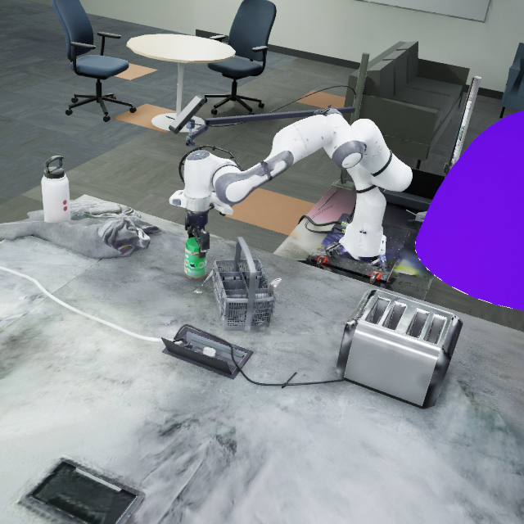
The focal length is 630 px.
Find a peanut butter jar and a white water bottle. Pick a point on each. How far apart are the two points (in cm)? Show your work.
Peanut butter jar: pixel (194, 264), depth ≈ 209.5 cm
White water bottle: pixel (59, 201), depth ≈ 222.3 cm
Gap across the image ≈ 53.6 cm
Depth gap = 222.3 − 209.5 = 12.8 cm
Straight-line distance = √(gap across the image² + depth gap²) = √(53.6² + 12.8²) = 55.1 cm
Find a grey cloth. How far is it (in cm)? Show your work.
Location: (122, 228)
Opposite edges: (3, 223), (157, 234)
Size in pixels = √((157 − 3)² + (234 − 223)²) = 154 px
Actual size ≈ 55.6 cm
Depth = focal length × actual size / size in pixels = 630 × 55.6 / 154 = 227.5 cm
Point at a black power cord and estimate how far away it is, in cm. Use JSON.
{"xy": [190, 346], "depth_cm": 183.8}
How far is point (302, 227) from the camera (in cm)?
267.4
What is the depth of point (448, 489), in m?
1.481
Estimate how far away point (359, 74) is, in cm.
279.2
